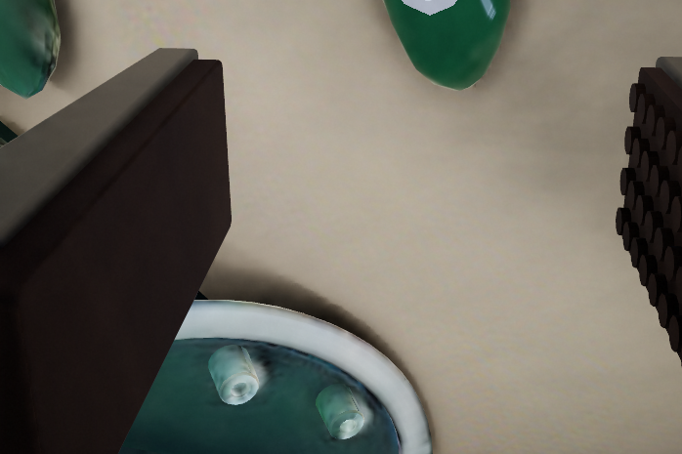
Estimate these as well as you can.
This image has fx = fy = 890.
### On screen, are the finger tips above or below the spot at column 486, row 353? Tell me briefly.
The finger tips appear above the spot at column 486, row 353 in the picture.

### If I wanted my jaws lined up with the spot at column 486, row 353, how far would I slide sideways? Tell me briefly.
Around 0.017 m to the right.

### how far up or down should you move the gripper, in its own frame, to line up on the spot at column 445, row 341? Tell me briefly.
0.080 m down.

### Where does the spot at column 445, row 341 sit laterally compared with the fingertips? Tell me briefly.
Close to 0.007 m to the right.

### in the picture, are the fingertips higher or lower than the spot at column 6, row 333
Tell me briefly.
The fingertips are higher in the picture.

